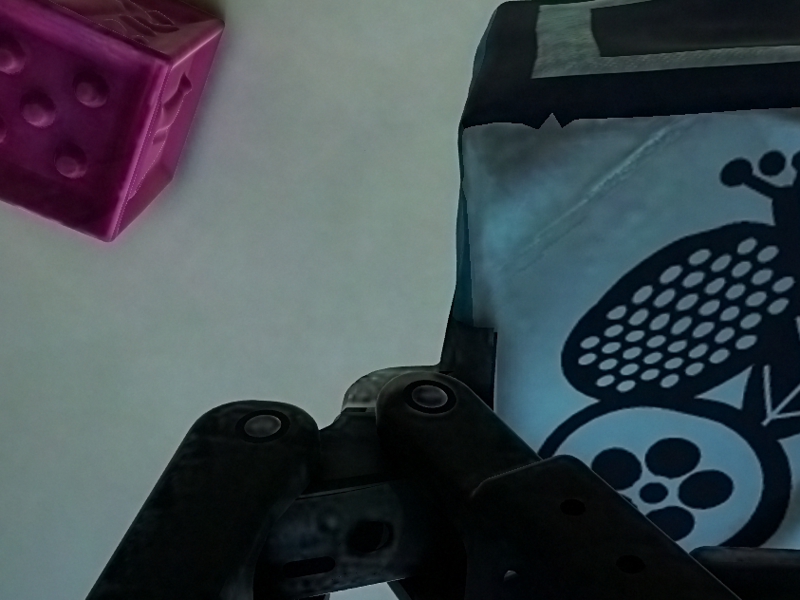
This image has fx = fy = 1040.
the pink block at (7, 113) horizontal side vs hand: left
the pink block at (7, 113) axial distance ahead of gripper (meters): 0.10
